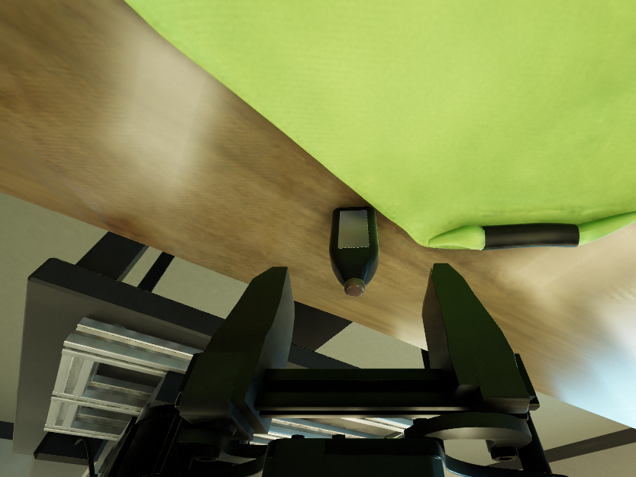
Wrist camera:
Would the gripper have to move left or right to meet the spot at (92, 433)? Should be left.
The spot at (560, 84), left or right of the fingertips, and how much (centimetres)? About 7.5 centimetres right.
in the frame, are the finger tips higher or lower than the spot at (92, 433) The finger tips are higher in the frame.
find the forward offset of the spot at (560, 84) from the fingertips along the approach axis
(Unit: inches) 1.8 inches from the fingertips.
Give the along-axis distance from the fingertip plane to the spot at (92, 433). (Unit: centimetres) 1.6 centimetres.
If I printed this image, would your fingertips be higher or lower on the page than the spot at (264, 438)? In the image, the fingertips appear higher than the spot at (264, 438).
